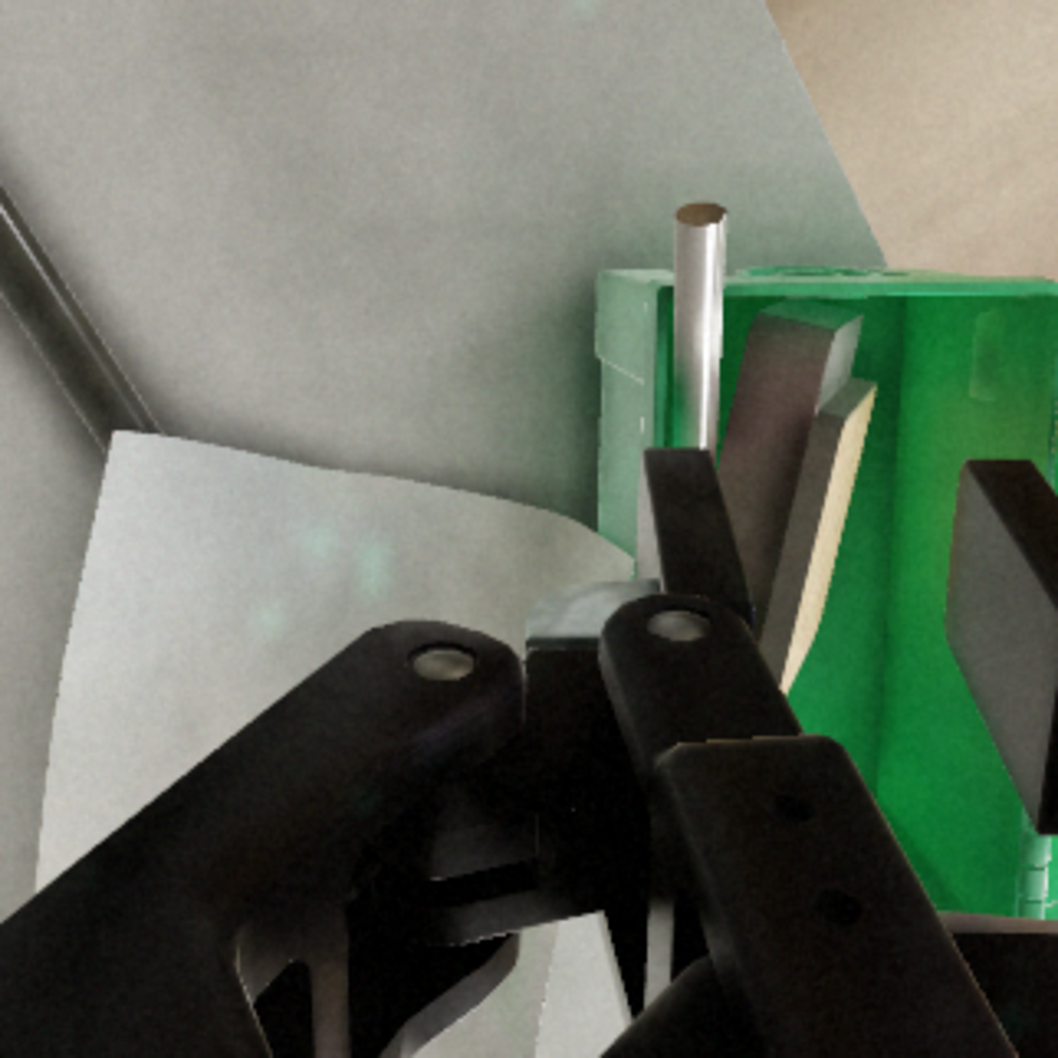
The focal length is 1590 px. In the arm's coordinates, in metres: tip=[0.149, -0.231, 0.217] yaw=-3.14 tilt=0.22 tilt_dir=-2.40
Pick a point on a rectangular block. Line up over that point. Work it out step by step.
Rectangular block: pixel (783, 622)
Where the gripper would land: (552, 293)
Offset right in the picture ≈ 0.032 m
Offset up in the picture ≈ -0.050 m
Picture right, in the arm's axes = (cos(yaw), sin(yaw)) = (cos(-3.14), sin(-3.14)) = (-1.000, -0.002)
Picture up, in the arm's axes = (-sin(yaw), cos(yaw)) = (0.002, -1.000)
Move = offset right * picture right + offset up * picture up = 0.032 * (-1.000, -0.002) + (-0.050) * (0.002, -1.000) = (-0.032, 0.050) m
Goal = tip + move = (0.149, -0.231) + (-0.032, 0.050) = (0.117, -0.181) m
Length of the move = sqrt((-0.032)^2 + 0.050^2) = 0.059 m
Lined up before moving (within 0.02 m)? 0.059 >= 0.02, so no
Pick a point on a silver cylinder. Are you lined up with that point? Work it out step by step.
Silver cylinder: pixel (698, 307)
Where the gripper would land: (552, 293)
Offset right in the picture ≈ 0.012 m
Offset up in the picture ≈ 0.009 m
Picture right, in the arm's axes = (cos(yaw), sin(yaw)) = (cos(-3.14), sin(-3.14)) = (-1.000, -0.002)
Picture up, in the arm's axes = (-sin(yaw), cos(yaw)) = (0.002, -1.000)
Move = offset right * picture right + offset up * picture up = 0.012 * (-1.000, -0.002) + 0.009 * (0.002, -1.000) = (-0.012, -0.009) m
Goal = tip + move = (0.149, -0.231) + (-0.012, -0.009) = (0.137, -0.240) m
Length of the move = sqrt((-0.012)^2 + (-0.009)^2) = 0.015 m
Lined up (within 0.02 m)? 0.015 < 0.02, so yes
